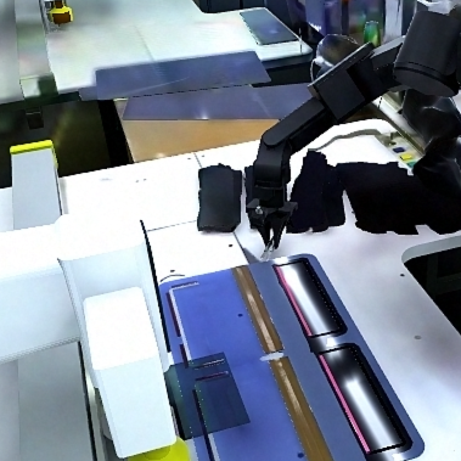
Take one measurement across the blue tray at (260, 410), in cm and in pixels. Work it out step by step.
Real span ≈ 35.5 cm
Edge pixels: (183, 398), (372, 351)
Span in the image = √((372 - 183)² + (398 - 351)²) = 195 px
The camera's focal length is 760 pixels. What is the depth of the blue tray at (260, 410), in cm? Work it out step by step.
Distance from the camera = focal length × real span / span in the image = 760 × 35.5 / 195 = 138.4 cm
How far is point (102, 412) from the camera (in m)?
1.313
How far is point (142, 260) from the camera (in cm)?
109.2
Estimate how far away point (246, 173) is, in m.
2.018
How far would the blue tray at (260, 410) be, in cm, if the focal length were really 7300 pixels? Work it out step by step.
Distance from the camera = focal length × real span / span in the image = 7300 × 35.5 / 195 = 1329.0 cm
